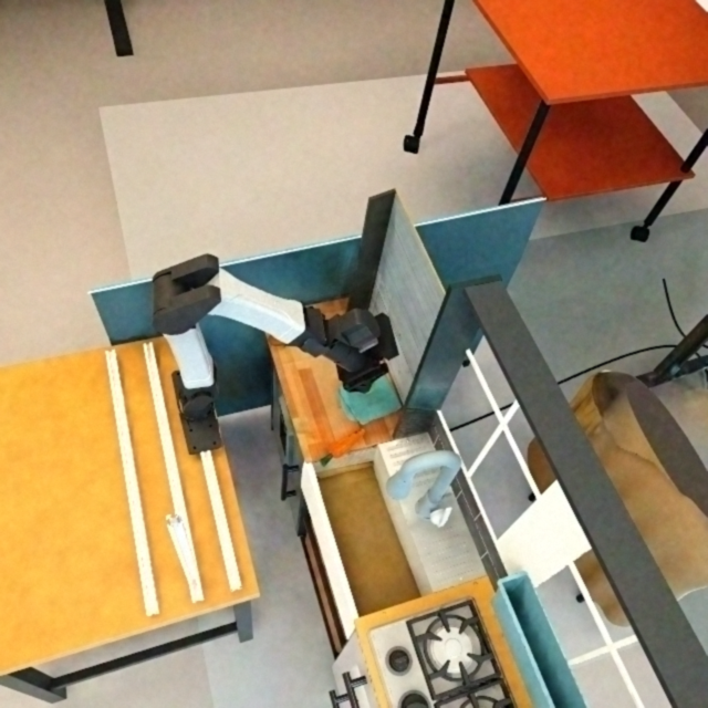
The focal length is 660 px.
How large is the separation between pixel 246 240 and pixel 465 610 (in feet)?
5.13

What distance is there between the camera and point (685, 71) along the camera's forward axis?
1.96 m

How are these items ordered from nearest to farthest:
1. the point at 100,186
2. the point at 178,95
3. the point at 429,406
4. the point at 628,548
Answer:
1. the point at 628,548
2. the point at 429,406
3. the point at 100,186
4. the point at 178,95

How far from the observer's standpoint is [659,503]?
1326mm

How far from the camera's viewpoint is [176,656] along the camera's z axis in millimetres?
1623

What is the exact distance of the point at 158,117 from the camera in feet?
8.78

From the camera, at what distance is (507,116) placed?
2395 millimetres

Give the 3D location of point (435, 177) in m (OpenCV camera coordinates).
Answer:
(0.330, -0.716, 2.675)

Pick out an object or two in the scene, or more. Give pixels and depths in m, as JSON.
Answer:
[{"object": "orange carrot", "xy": [335, 448], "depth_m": 1.361}, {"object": "tap spout", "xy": [402, 489], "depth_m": 1.184}, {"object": "oven door", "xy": [357, 693], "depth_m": 1.391}]

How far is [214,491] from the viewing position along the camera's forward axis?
1.30 meters

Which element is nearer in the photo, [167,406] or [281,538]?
[167,406]

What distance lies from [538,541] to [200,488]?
657 millimetres

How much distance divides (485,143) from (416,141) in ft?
1.10

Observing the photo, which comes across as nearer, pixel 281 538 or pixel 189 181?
pixel 281 538

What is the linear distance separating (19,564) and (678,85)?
2.08 meters

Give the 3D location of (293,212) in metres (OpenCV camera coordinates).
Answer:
(-0.227, -0.530, 2.477)

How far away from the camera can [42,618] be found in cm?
115.9

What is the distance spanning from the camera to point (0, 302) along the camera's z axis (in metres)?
2.12
